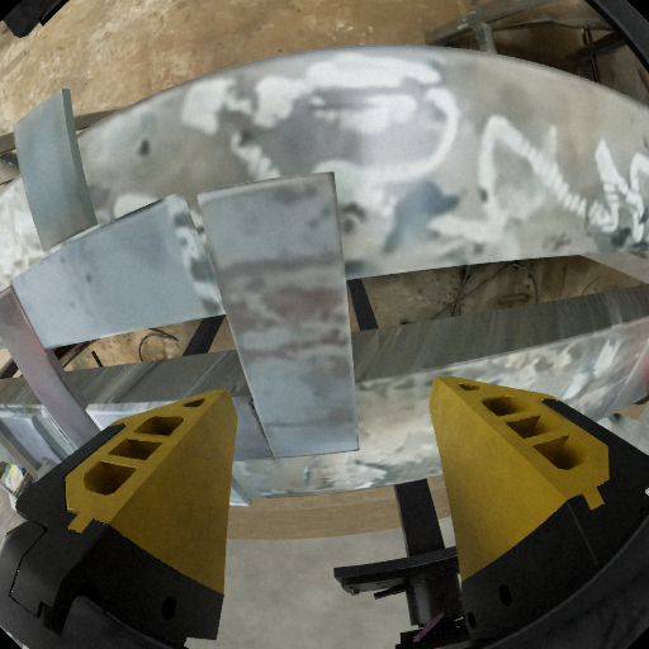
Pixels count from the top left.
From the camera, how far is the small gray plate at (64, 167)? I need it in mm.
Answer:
around 67 millimetres
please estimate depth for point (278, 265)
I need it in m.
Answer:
around 0.091 metres
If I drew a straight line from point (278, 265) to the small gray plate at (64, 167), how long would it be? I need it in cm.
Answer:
around 8.6 centimetres
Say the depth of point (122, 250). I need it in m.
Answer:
around 0.085 metres
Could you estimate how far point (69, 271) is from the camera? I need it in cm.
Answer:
around 8.7 centimetres
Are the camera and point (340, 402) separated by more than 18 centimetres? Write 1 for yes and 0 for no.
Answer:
0
